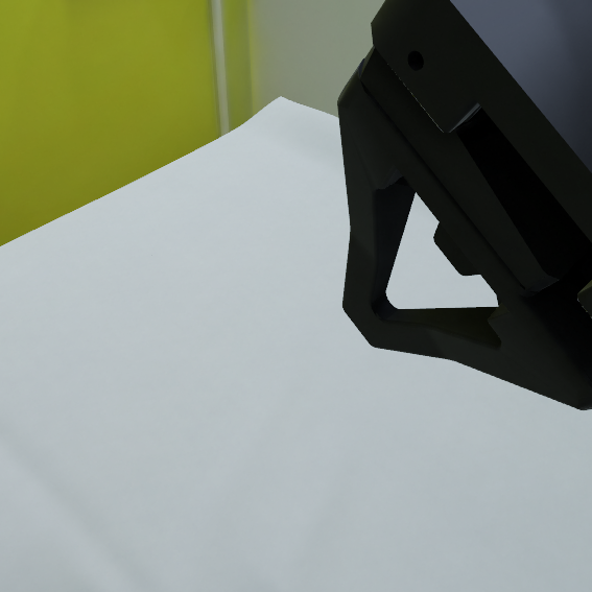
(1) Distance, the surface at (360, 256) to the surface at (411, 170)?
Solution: 4.7 cm
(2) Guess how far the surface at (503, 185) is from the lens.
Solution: 10.0 cm
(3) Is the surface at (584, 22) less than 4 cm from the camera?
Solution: no
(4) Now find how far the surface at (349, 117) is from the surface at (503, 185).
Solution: 2.8 cm
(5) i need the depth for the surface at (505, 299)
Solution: 10.4 cm
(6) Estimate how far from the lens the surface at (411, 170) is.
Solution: 10.5 cm
